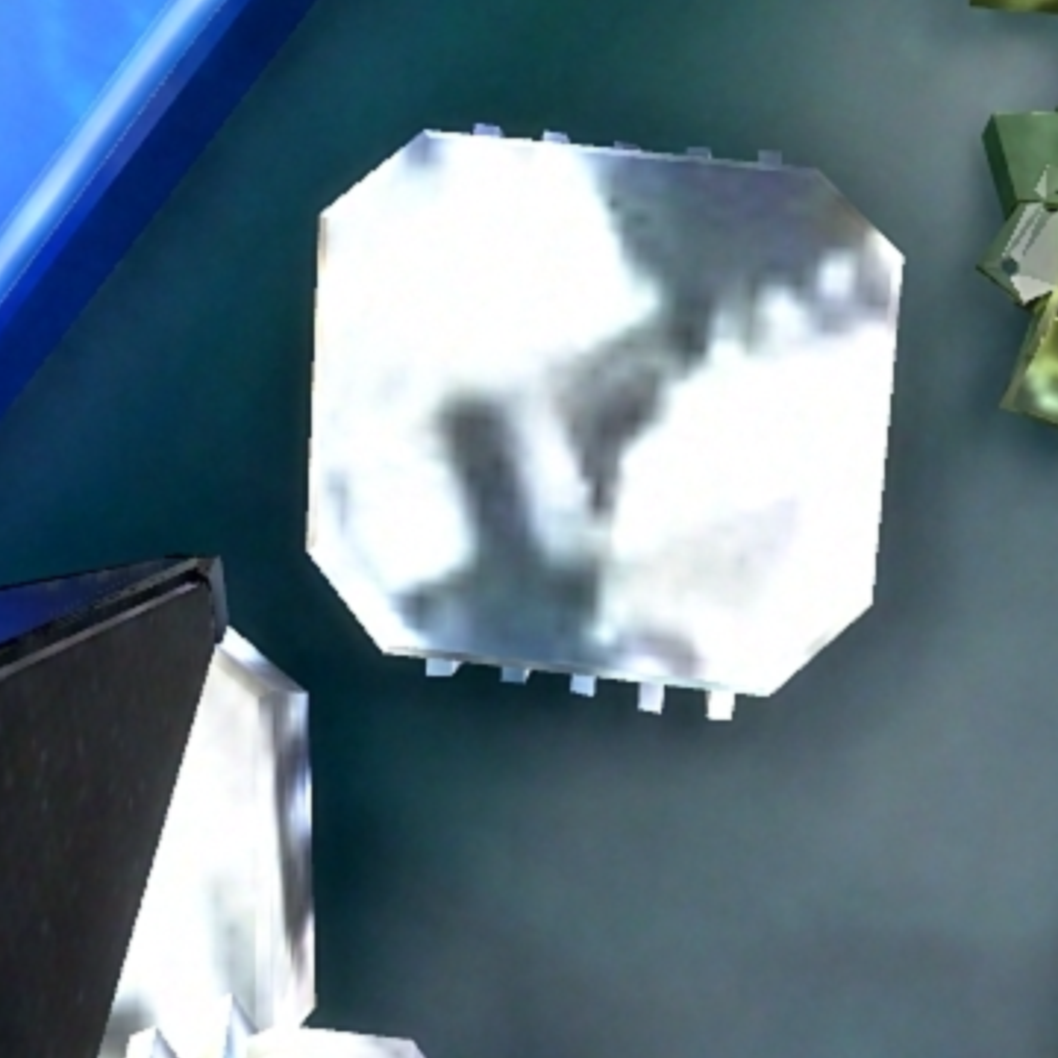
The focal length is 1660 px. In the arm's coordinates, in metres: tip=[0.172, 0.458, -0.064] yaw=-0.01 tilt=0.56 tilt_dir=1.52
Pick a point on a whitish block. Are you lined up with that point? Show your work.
Whitish block: pixel (486, 327)
Where the gripper would land: (778, 604)
Gap right in the image ≈ -0.023 m
Gap up in the image ≈ 0.021 m
Image right, in the arm's axes = (cos(yaw), sin(yaw)) = (cos(-0.01), sin(-0.01)) = (1.000, -0.010)
Image up, in the arm's axes = (-sin(yaw), cos(yaw)) = (0.010, 1.000)
Move = gap right · image right + gap up · image up = -0.023 · (1.000, -0.010) + 0.021 · (0.010, 1.000) = (-0.023, 0.021) m
Target = tip + move = (0.172, 0.458) + (-0.023, 0.021) = (0.149, 0.479) m
Length of the move = √((-0.023)² + 0.021²) = 0.031 m
Lined up (within 0.02 m)? 0.031 ≥ 0.02, so no
